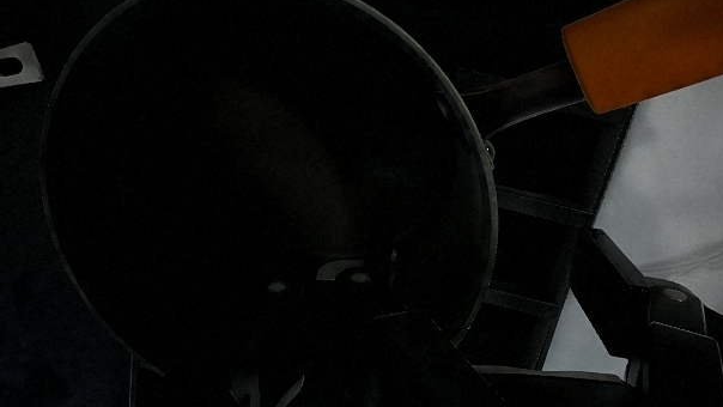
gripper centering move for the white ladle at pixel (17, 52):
250 millimetres left, then 47 millimetres up
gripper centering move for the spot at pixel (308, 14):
70 millimetres left, then 69 millimetres up
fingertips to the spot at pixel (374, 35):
40 millimetres left, then 59 millimetres up, then 119 millimetres forward
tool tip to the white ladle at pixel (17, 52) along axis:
148 millimetres
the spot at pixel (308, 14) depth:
240 millimetres
